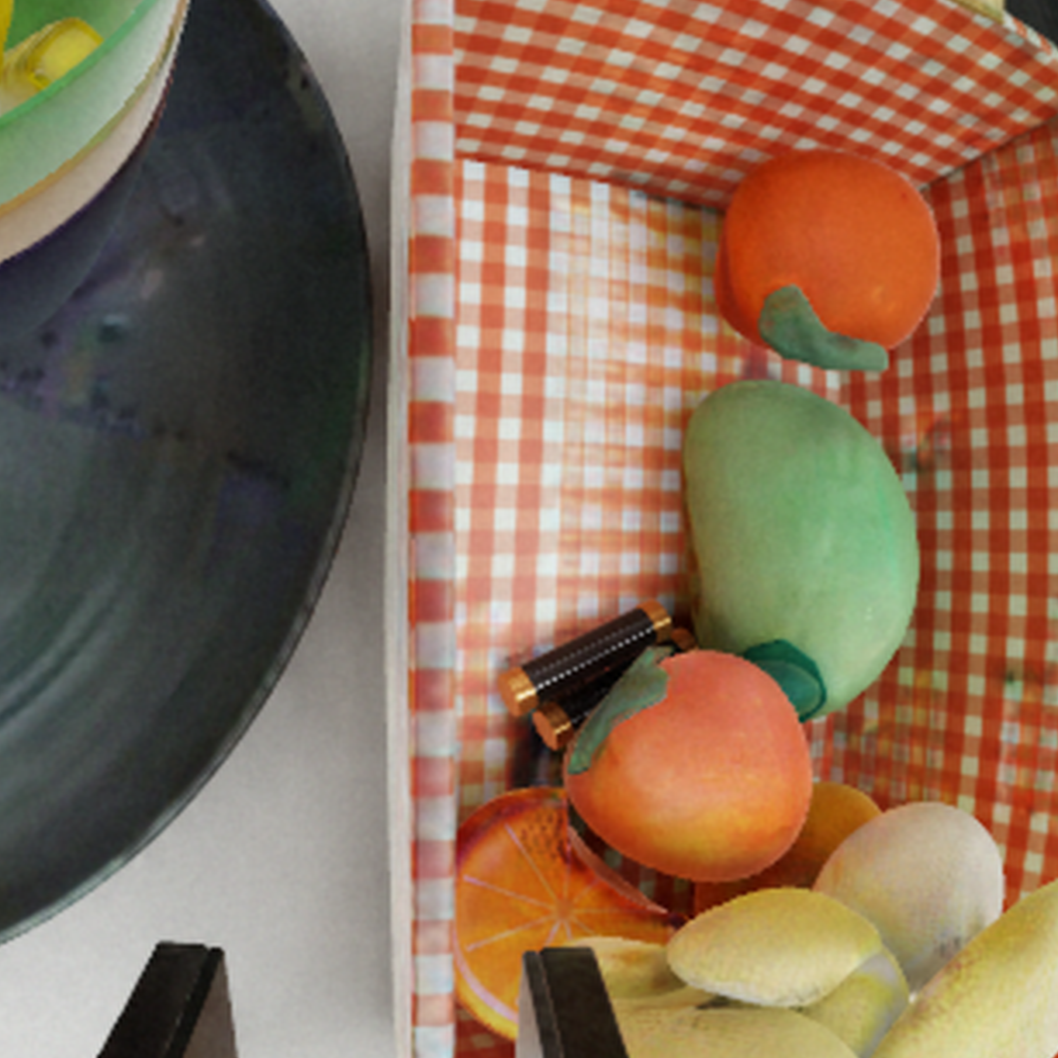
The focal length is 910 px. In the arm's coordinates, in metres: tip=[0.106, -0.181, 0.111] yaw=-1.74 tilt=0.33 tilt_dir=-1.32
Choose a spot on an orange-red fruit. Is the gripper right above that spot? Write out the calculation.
Orange-red fruit: pixel (696, 731)
Spot straight below the gripper: (240, 767)
Gap right in the picture ~ 0.081 m
Gap up in the picture ~ 0.014 m
Picture right, in the arm's axes = (cos(yaw), sin(yaw)) = (cos(-1.74), sin(-1.74)) = (-0.168, -0.986)
Picture up, in the arm's axes = (-sin(yaw), cos(yaw)) = (0.986, -0.168)
Move = gap right * picture right + gap up * picture up = 0.081 * (-0.168, -0.986) + 0.014 * (0.986, -0.168) = (0.000, -0.082) m
Goal = tip + move = (0.106, -0.181) + (0.000, -0.082) = (0.106, -0.263) m
Length of the move = sqrt(0.000**2 + (-0.082)**2) = 0.082 m
Lined up (within 0.02 m)? 0.082 >= 0.02, so no
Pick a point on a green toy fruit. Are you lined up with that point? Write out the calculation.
Green toy fruit: pixel (796, 589)
Spot straight below the gripper: (240, 767)
Gap right in the picture ~ 0.112 m
Gap up in the picture ~ 0.041 m
Picture right, in the arm's axes = (cos(yaw), sin(yaw)) = (cos(-1.74), sin(-1.74)) = (-0.168, -0.986)
Picture up, in the arm's axes = (-sin(yaw), cos(yaw)) = (0.986, -0.168)
Move = gap right * picture right + gap up * picture up = 0.112 * (-0.168, -0.986) + 0.041 * (0.986, -0.168) = (0.022, -0.117) m
Goal = tip + move = (0.106, -0.181) + (0.022, -0.117) = (0.128, -0.298) m
Length of the move = sqrt(0.022**2 + (-0.117)**2) = 0.119 m
Lined up (within 0.02 m)? 0.119 >= 0.02, so no
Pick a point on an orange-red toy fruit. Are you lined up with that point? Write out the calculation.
Orange-red toy fruit: pixel (817, 247)
Spot straight below the gripper: (240, 767)
Gap right in the picture ~ 0.109 m
Gap up in the picture ~ 0.114 m
Picture right, in the arm's axes = (cos(yaw), sin(yaw)) = (cos(-1.74), sin(-1.74)) = (-0.168, -0.986)
Picture up, in the arm's axes = (-sin(yaw), cos(yaw)) = (0.986, -0.168)
Move = gap right * picture right + gap up * picture up = 0.109 * (-0.168, -0.986) + 0.114 * (0.986, -0.168) = (0.094, -0.127) m
Goal = tip + move = (0.106, -0.181) + (0.094, -0.127) = (0.200, -0.308) m
Length of the move = sqrt(0.094**2 + (-0.127)**2) = 0.158 m
Lined up (within 0.02 m)? 0.158 >= 0.02, so no
